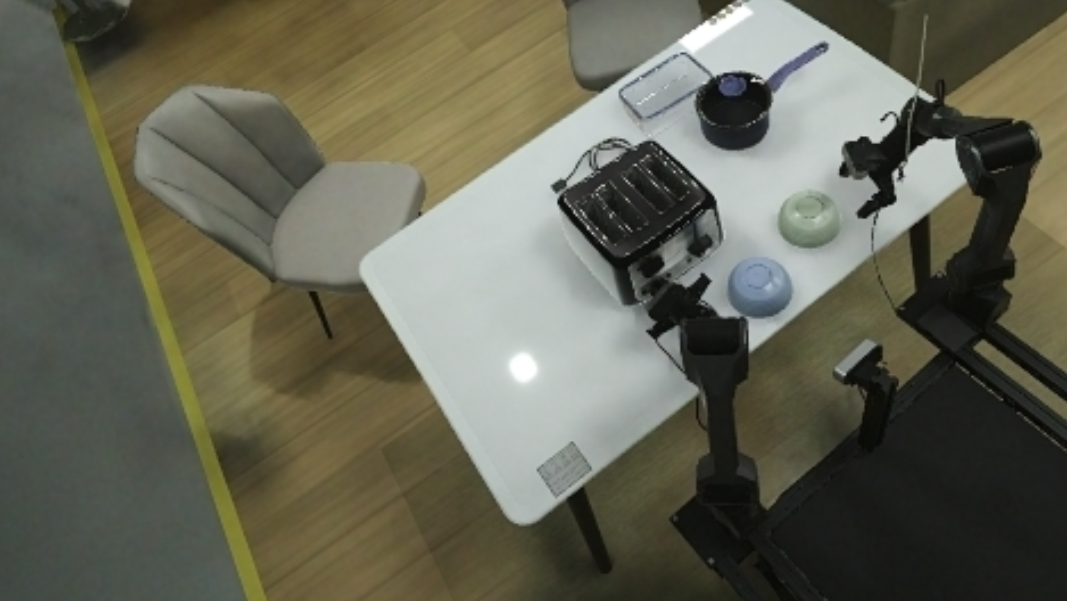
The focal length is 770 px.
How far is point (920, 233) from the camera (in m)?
1.826
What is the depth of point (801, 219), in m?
1.559
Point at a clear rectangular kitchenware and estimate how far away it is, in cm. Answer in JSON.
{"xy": [688, 78], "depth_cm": 180.5}
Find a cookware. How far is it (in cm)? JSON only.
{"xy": [747, 94], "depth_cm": 170.2}
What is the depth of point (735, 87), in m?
1.695
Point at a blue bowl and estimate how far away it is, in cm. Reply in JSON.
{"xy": [770, 294], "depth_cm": 149.4}
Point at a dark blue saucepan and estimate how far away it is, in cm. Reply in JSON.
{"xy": [751, 137], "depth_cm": 171.5}
